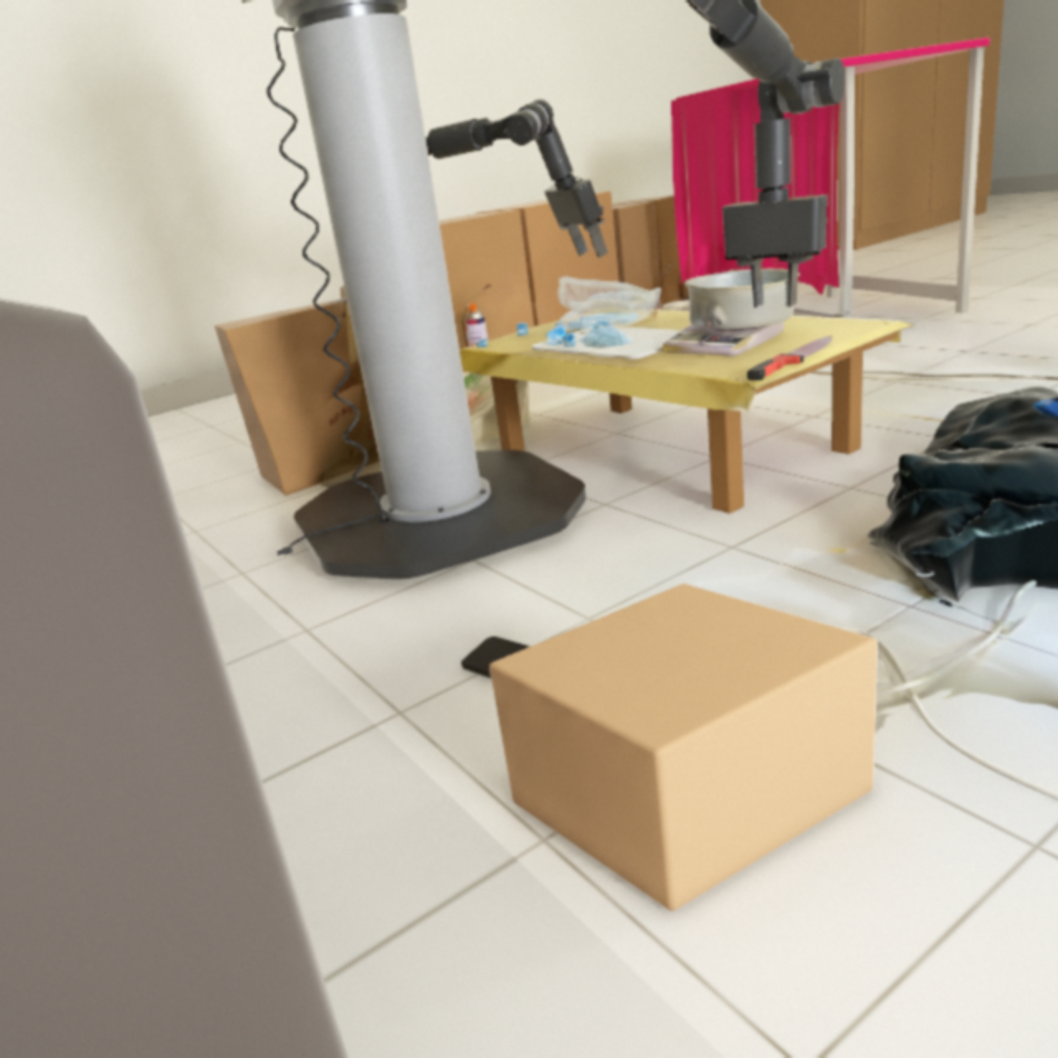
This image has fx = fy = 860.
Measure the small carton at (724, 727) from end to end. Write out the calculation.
True size ~ 35.5 cm
Opposite edges: (525, 810), (876, 664)
Size in pixels = sqrt((876 - 525)**2 + (810 - 664)**2) = 380 px
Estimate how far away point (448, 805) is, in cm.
89.6
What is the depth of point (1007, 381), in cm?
189.8
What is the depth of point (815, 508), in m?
1.436
